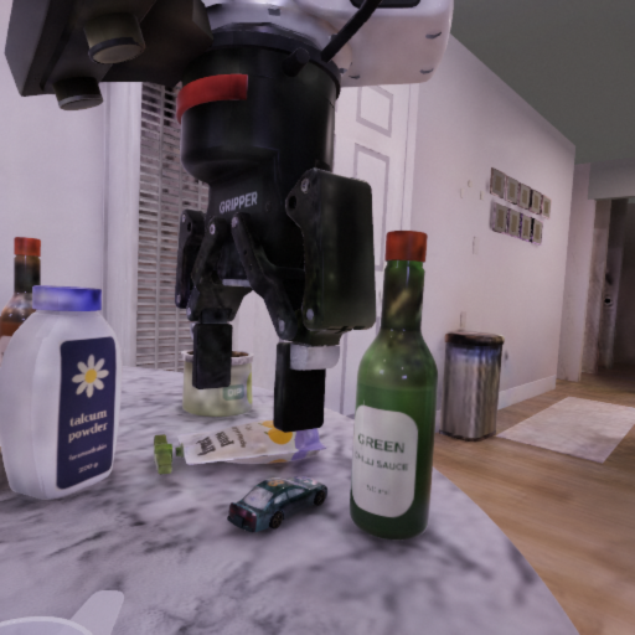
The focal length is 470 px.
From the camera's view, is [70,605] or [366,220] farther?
[70,605]

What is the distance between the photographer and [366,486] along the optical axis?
0.268 m

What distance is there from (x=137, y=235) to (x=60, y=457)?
114.1 centimetres

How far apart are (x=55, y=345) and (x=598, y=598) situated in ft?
5.668

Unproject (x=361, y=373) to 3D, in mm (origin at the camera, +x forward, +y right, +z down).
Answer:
(274, 26, 33)

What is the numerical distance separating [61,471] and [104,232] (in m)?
1.274

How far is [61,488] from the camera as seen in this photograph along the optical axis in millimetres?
292

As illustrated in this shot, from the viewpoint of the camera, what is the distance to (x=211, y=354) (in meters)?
0.269

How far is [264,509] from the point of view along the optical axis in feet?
0.881

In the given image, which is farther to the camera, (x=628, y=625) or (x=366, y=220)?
(x=628, y=625)

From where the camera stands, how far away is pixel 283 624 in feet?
0.644

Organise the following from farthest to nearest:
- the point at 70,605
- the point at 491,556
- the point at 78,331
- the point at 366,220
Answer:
the point at 78,331 > the point at 491,556 > the point at 70,605 > the point at 366,220

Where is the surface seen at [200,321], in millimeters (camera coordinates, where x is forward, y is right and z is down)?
(268, -67, 2)

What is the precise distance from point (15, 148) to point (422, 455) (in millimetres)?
1408

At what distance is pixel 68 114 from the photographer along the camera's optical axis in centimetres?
132.9

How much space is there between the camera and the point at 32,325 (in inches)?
11.33

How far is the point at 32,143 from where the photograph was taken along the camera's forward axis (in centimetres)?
127.0
